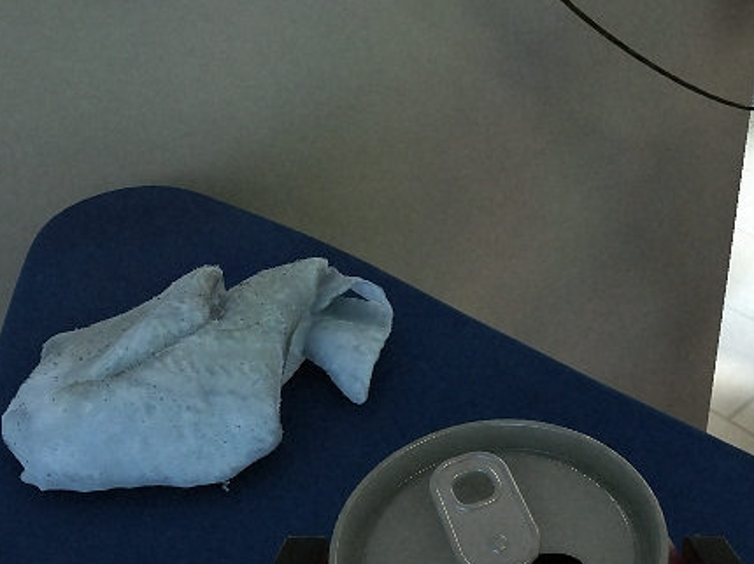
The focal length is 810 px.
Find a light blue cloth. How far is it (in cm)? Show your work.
Position in the image: (207, 377)
Edge pixels: (24, 468), (385, 296)
Size in the image = √((385 - 24)² + (468 - 296)²) = 400 px
Actual size ≈ 15.4 cm
Distance = focal length × actual size / size in the image = 810 × 15.4 / 400 = 31.2 cm
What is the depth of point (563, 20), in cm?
70.9
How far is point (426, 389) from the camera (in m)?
0.350
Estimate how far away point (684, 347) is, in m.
1.106
